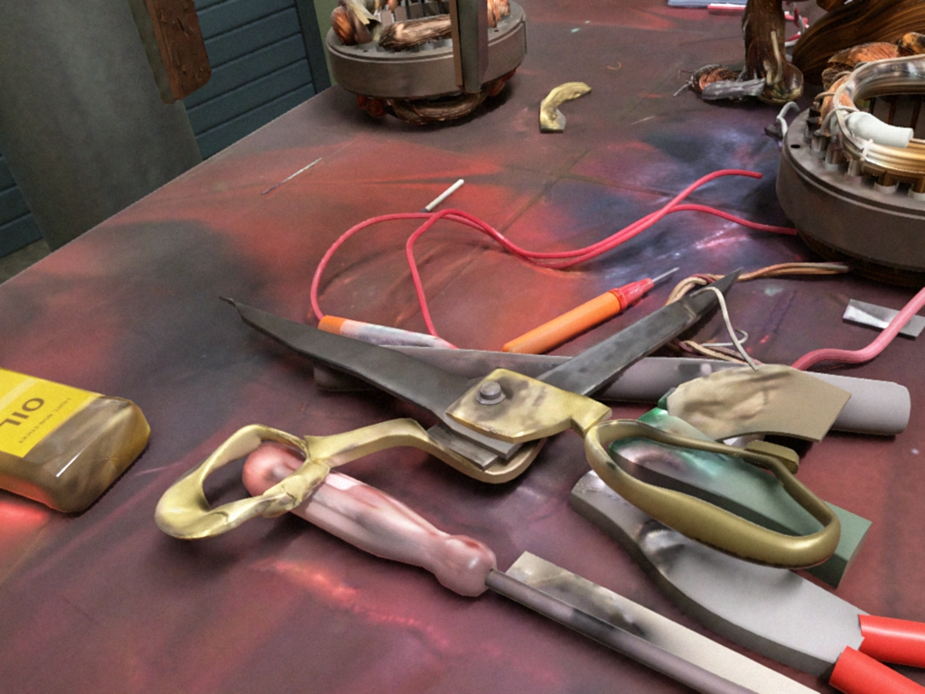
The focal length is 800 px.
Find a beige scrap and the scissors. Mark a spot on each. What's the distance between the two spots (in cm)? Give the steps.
Beige scrap: at (789, 414), depth ≈ 25.6 cm
Scissors: at (509, 407), depth ≈ 26.0 cm
Offset across the image ≈ 9.0 cm
Depth offset = 26.0 - 25.6 = 0.4 cm
Distance = √(offset across the image² + depth offset²) = √(9.0² + 0.4²) = 9.0 cm
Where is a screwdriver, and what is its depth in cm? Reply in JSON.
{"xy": [343, 497], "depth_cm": 24.9}
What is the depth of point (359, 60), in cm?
48.1
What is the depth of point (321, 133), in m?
0.52
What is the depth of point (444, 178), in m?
0.45
